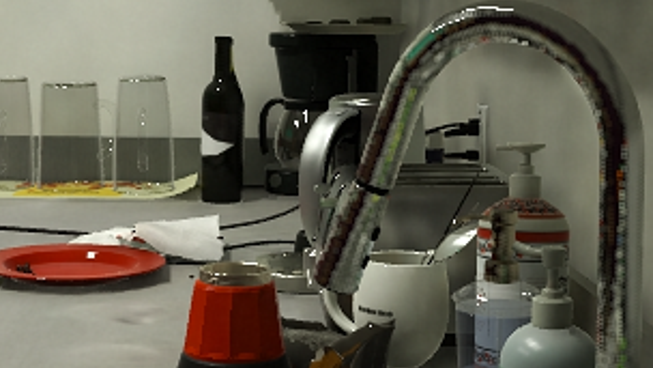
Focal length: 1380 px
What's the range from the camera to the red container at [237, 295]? 1.32 m
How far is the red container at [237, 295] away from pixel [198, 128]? 1.52 m
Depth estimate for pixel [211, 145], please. 2.54 m
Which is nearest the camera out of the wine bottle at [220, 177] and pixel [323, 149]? pixel [323, 149]
